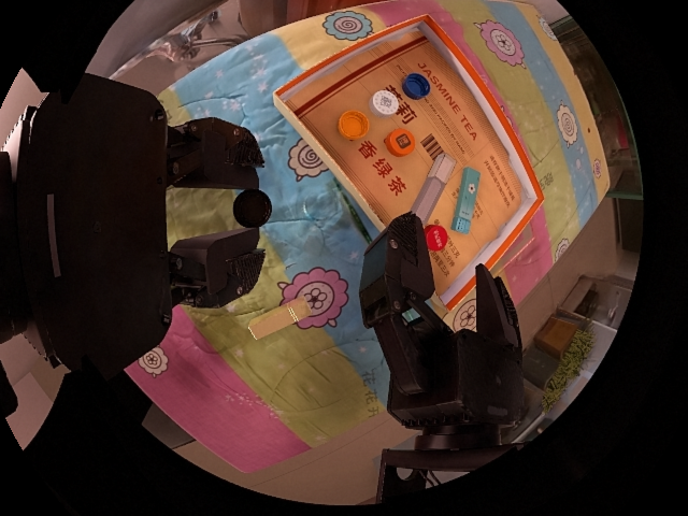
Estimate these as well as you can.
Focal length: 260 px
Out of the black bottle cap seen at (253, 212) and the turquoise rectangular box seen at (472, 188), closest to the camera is the black bottle cap.
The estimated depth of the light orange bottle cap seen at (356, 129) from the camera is 10 inches.
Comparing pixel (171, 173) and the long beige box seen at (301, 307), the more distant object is the long beige box seen at (301, 307).
